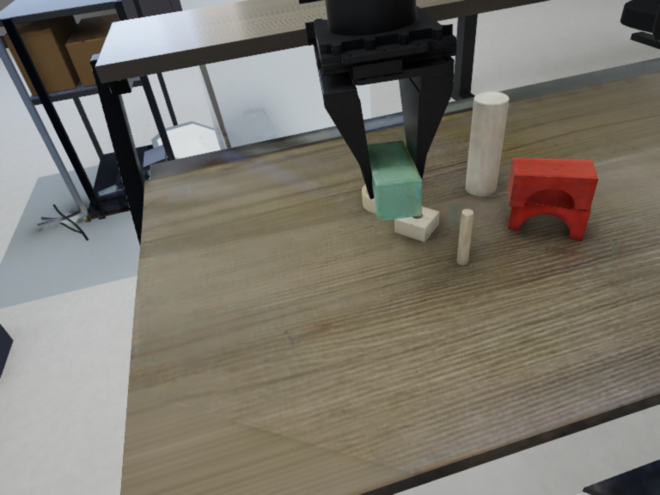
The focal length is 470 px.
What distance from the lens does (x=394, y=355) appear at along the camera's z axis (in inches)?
12.51

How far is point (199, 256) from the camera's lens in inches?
16.60

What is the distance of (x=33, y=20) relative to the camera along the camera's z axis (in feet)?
4.66

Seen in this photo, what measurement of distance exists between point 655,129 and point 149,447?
577 mm

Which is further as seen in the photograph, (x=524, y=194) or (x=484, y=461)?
(x=524, y=194)

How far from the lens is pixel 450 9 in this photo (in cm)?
50.3

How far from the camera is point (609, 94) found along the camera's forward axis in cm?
60.1

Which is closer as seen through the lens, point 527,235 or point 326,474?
point 326,474

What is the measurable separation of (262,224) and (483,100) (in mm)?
225

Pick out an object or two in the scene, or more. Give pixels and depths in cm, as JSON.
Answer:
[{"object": "tall cylinder", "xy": [493, 118], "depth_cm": 40.1}, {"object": "red arch", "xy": [579, 177], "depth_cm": 35.6}, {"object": "green arch", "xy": [391, 157], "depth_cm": 32.8}, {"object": "thin wooden peg", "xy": [464, 245], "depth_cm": 36.7}]

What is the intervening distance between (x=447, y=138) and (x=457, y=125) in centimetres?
3.6

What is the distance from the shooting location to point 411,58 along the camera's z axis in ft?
0.93

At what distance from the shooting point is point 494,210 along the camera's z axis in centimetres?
43.3

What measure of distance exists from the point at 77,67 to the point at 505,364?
1690mm

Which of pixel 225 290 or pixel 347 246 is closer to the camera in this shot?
pixel 225 290

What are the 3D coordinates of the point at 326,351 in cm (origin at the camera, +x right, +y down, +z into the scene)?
(-0.3, 7.2, 32.5)

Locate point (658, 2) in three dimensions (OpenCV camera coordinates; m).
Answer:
(1.190, -0.888, 1.719)

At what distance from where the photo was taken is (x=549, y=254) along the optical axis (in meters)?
0.38
